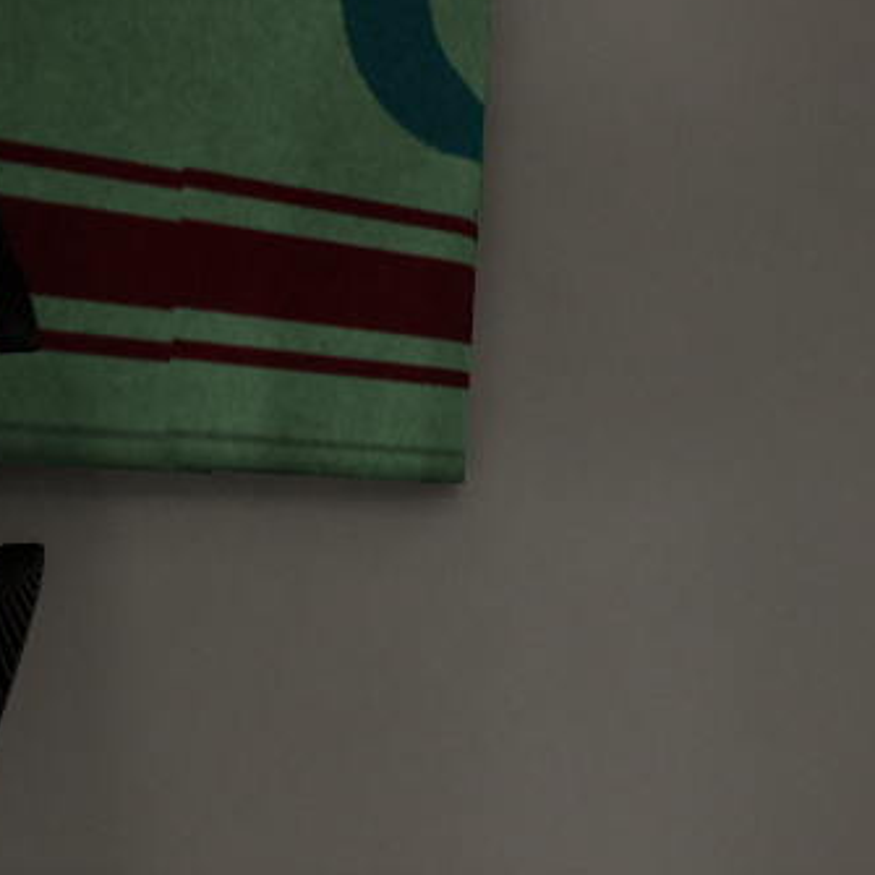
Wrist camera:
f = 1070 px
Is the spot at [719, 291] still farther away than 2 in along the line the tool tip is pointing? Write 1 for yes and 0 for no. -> 1
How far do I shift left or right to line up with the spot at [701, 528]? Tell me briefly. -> Around 5.9 in to the right.
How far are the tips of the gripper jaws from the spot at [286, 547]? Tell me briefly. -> 2.9 in away.
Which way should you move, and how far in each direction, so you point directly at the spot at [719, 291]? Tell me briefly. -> Go 6.1 in to the right and 1.7 in up.
